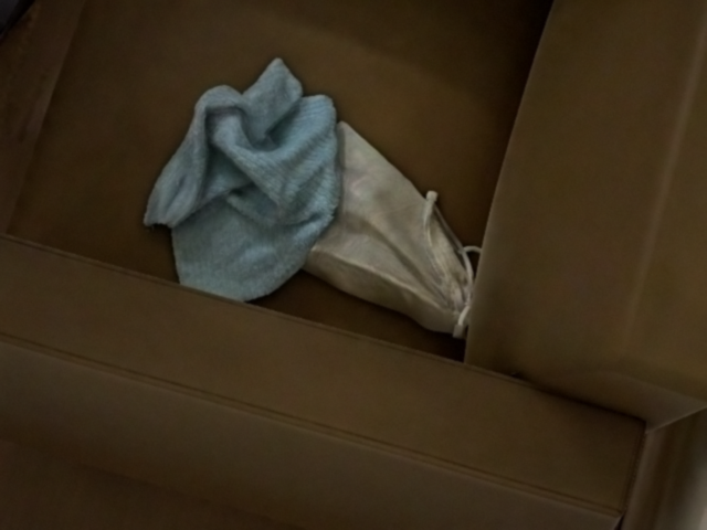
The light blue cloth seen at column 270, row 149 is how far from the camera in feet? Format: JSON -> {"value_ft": 8.0}
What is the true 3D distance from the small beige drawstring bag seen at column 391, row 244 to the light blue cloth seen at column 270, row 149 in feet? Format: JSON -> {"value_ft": 0.5}
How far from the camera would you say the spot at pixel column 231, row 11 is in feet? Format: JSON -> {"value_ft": 8.2}
